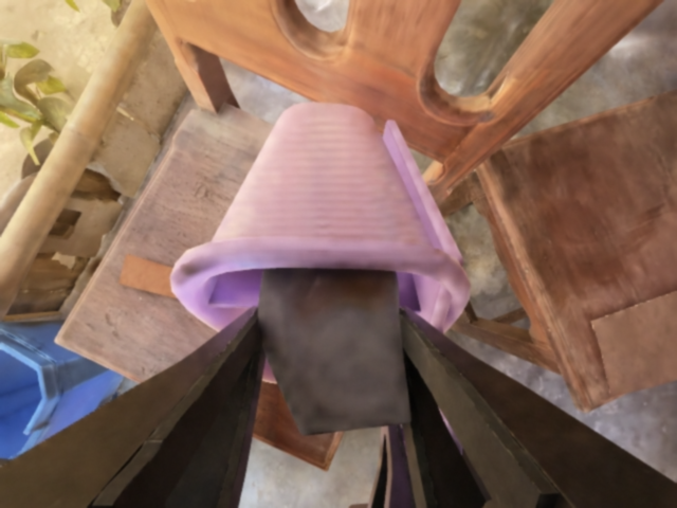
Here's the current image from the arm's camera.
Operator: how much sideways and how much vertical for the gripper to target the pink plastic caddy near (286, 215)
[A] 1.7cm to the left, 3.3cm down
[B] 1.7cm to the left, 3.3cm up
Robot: [B] 1.7cm to the left, 3.3cm up
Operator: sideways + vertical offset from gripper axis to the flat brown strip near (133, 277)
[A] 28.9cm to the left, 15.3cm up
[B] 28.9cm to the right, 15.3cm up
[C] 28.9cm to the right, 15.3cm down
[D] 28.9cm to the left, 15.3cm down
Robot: [D] 28.9cm to the left, 15.3cm down
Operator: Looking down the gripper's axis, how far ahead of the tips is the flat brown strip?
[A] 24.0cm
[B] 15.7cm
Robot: [A] 24.0cm
